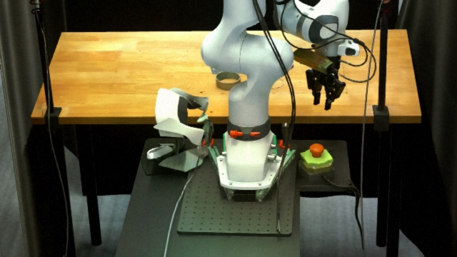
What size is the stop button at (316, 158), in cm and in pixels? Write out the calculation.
Actual size ≈ 10.8 cm
Edge pixels: (316, 143), (316, 182)
Apparent size = 182 - 143 = 39 px
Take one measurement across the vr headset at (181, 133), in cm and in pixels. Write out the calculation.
Actual size ≈ 23.9 cm
Edge pixels: (180, 90), (183, 171)
Apparent size = √((183 - 180)² + (171 - 90)²) = 81 px
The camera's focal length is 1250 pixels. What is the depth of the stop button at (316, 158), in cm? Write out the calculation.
Depth = focal length × actual size / apparent size = 1250 × 10.8 / 39 = 346.2 cm
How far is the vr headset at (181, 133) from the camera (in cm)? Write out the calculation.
Depth = focal length × actual size / apparent size = 1250 × 23.9 / 81 = 368.8 cm
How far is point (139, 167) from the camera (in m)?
3.624
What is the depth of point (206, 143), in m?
3.654
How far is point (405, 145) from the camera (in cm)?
445.9
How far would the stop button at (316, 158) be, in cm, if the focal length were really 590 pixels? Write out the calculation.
Depth = focal length × actual size / apparent size = 590 × 10.8 / 39 = 163.4 cm
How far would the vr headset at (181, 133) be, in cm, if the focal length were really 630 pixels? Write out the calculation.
Depth = focal length × actual size / apparent size = 630 × 23.9 / 81 = 185.9 cm
